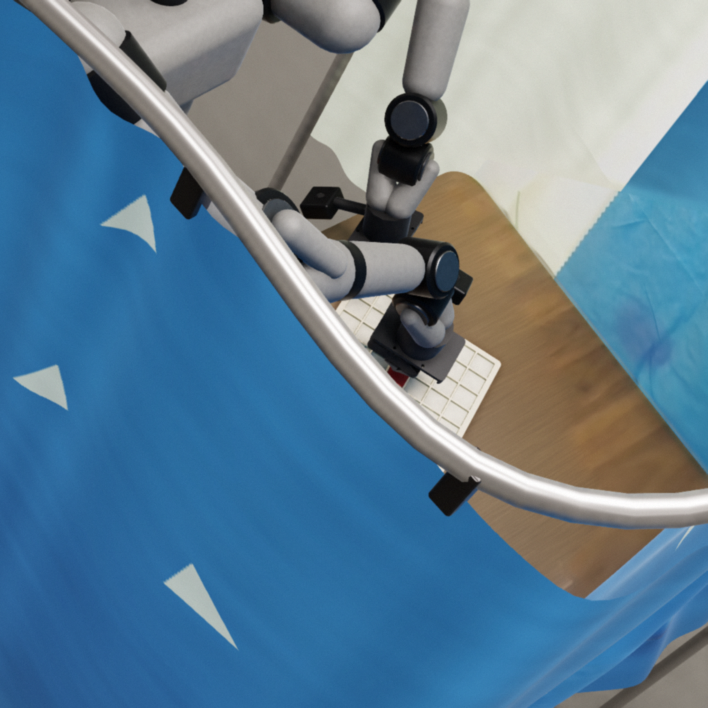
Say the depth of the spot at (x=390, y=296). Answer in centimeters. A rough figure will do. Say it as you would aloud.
Two hundred twenty-three centimetres

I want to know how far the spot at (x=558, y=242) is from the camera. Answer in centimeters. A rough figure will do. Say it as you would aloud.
Two hundred thirty-three centimetres

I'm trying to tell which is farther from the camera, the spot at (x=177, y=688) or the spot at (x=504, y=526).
The spot at (x=504, y=526)

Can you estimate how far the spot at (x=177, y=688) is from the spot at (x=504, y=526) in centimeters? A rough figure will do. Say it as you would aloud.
Eighty-five centimetres

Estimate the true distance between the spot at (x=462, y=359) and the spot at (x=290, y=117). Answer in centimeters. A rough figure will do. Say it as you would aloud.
One hundred twenty-four centimetres

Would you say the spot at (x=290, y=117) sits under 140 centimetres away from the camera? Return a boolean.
False

